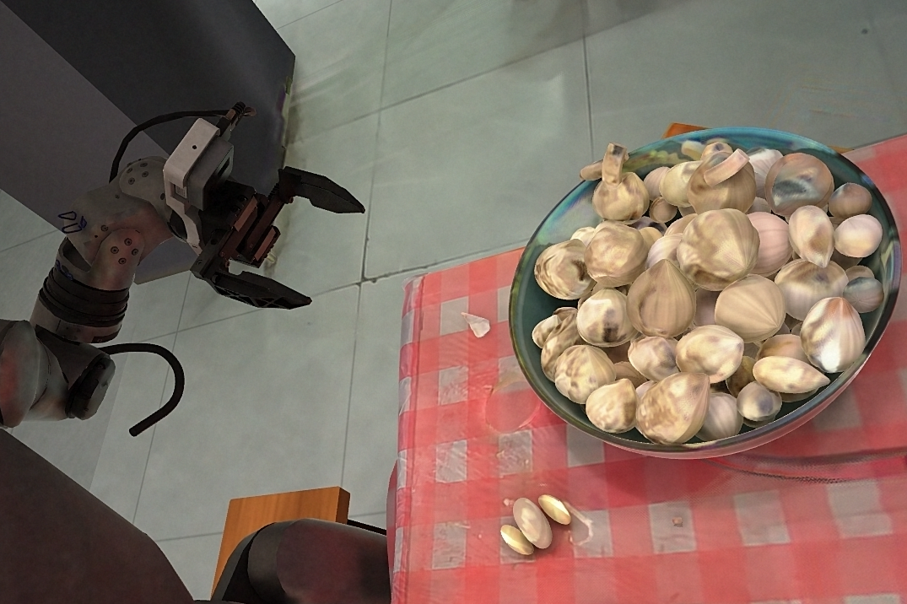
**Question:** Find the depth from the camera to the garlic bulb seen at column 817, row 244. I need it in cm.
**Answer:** 47.0 centimeters

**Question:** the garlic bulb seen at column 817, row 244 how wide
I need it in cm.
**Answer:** 3.1 centimeters

